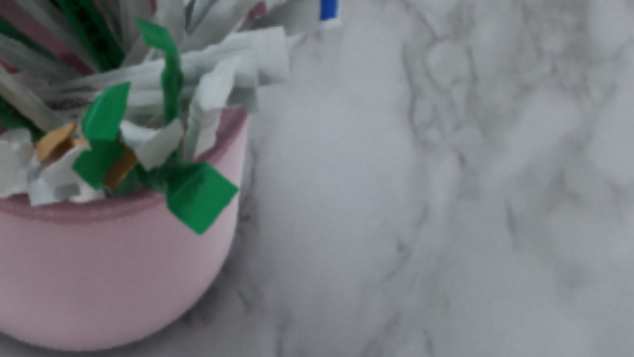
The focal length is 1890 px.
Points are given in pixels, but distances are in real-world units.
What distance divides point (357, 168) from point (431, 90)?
0.041 meters

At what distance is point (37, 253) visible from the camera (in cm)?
54.1

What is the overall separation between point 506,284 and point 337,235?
0.204 ft

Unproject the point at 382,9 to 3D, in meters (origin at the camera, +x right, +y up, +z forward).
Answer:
(0.024, 0.062, 0.695)

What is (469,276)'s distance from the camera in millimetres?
665

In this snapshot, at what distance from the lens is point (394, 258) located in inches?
26.17

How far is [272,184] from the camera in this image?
0.669m

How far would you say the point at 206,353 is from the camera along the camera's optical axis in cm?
64.7

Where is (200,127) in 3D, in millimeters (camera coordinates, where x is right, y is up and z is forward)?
(-29, 13, 472)

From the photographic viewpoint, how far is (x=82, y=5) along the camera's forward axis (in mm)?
562

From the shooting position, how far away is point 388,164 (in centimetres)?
67.6

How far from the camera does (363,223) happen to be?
668 mm

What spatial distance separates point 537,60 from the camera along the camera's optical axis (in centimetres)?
69.5

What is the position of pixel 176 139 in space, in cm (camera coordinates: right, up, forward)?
(-3.3, 0.9, 44.7)
